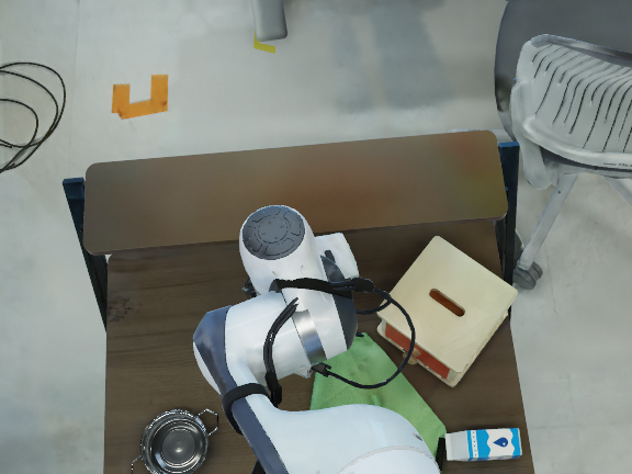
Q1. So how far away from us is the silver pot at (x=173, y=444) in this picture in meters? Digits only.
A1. 1.25

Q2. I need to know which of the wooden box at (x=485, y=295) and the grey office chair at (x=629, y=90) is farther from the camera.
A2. grey office chair

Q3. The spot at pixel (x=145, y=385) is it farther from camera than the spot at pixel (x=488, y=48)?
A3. no

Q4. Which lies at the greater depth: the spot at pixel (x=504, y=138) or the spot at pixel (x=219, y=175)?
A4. spot at pixel (x=504, y=138)

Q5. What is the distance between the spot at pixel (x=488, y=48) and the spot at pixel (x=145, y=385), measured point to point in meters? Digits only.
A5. 1.45

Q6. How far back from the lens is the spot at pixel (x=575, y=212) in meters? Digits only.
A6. 2.10

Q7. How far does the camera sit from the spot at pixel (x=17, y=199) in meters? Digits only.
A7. 2.20

